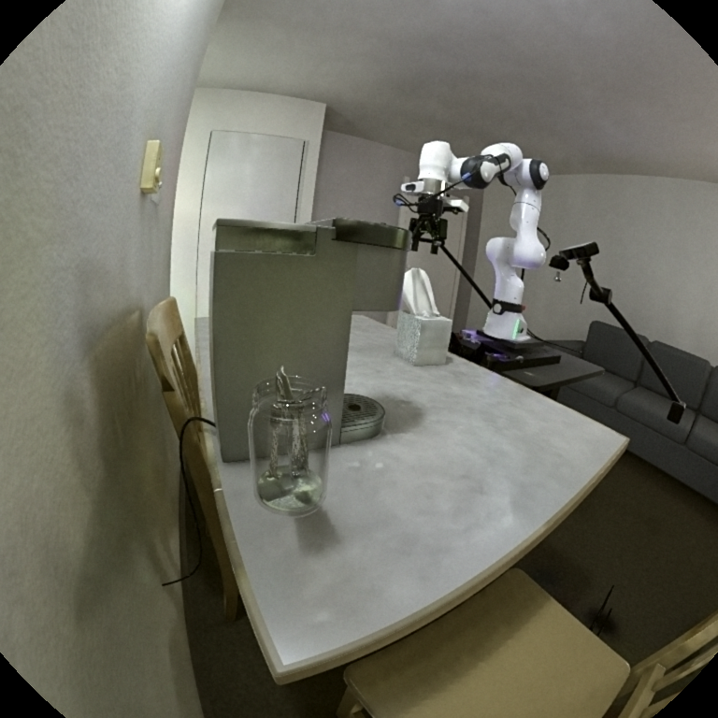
### How far is the chair near (525, 644) located from the tissue box near (415, 336)? Report lengths in inches. Just the number.
29.8

### Under 40 in from the camera, the tissue box near (415, 336)?
yes

### How far into the scene is the gray coffee maker near (286, 297), counting from the camera? Report lengths in inches. Just the number.
13.5

### How far does the chair near (525, 644) lie from the point of view of this shot? Report lengths in inches. Just the number.
13.9

### Determine whether the glass jar near (278, 448) is located at a distance greater than 6.9 in from the camera.
yes

### is point (437, 604) further away than 3.5 in from cam
yes

### how far apart the gray coffee maker near (286, 297) and the glass jar near (278, 448)
Report lengths in inches. Just the number.
6.5

